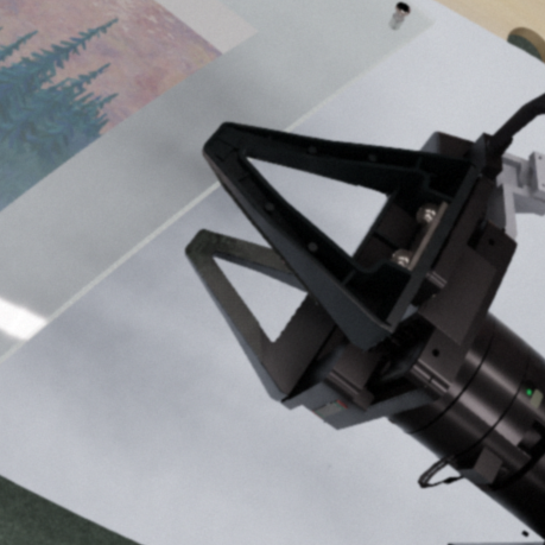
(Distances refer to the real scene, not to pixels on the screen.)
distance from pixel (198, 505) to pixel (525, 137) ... 39.0 centimeters
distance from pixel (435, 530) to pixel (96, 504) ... 26.6 centimeters
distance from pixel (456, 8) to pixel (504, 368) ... 39.9 centimeters
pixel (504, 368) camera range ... 19.9 centimeters
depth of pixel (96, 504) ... 40.0 centimeters
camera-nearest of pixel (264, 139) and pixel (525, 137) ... pixel (264, 139)
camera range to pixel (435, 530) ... 43.4 centimeters
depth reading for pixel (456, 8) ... 48.4 centimeters
